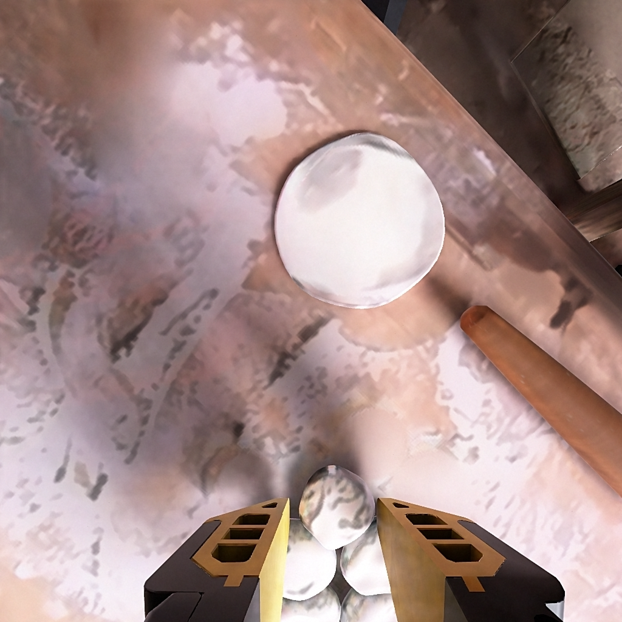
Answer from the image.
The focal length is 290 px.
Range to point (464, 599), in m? About 0.063m.
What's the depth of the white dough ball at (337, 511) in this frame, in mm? About 123mm.
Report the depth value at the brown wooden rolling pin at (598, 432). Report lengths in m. About 0.108m.
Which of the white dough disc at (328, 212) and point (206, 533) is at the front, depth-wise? Point (206, 533).
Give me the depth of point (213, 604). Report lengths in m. About 0.058m.
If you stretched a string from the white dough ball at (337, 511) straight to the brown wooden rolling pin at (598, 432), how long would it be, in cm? About 10.3cm.
